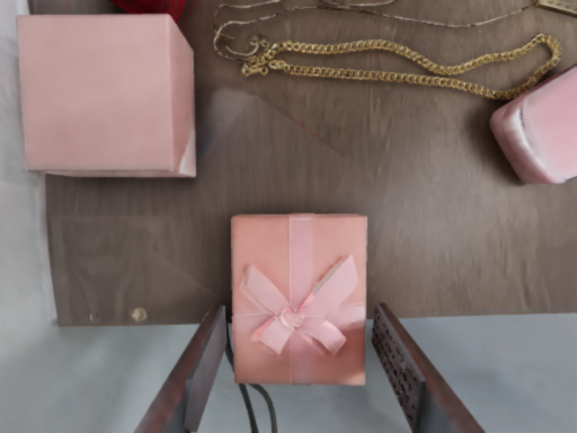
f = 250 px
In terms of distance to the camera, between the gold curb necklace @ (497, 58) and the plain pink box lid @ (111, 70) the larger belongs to the gold curb necklace.
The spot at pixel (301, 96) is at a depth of 15.2 cm.
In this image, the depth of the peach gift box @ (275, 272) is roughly 13.1 cm.
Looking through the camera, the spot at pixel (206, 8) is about 14.9 cm away.
